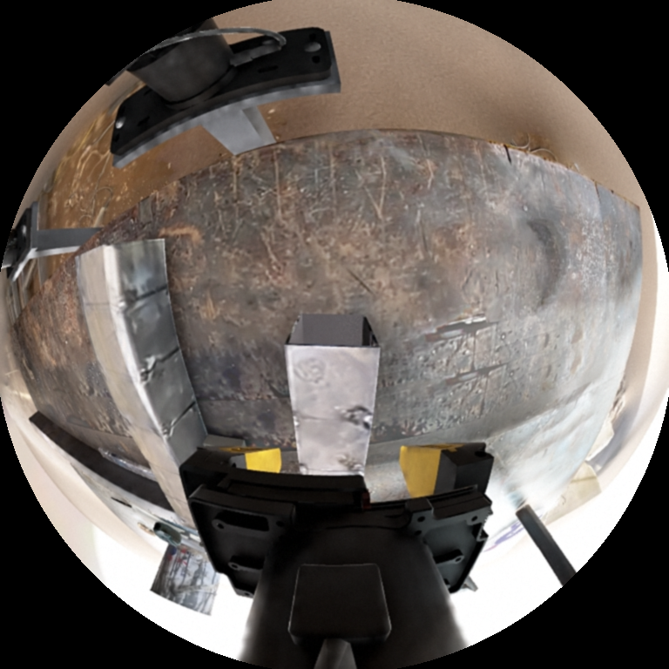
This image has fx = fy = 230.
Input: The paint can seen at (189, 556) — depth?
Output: approx. 32.9 centimeters
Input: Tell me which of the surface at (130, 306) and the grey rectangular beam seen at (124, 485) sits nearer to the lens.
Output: the surface at (130, 306)
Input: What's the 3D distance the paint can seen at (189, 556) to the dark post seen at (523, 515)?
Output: approx. 82.3 centimeters
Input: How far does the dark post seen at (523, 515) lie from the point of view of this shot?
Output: approx. 28.6 centimeters
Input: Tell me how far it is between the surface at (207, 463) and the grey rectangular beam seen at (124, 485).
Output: approx. 34.7 centimeters
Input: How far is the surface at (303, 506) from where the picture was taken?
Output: approx. 5.6 centimeters
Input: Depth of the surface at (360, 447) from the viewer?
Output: approx. 13.5 centimeters
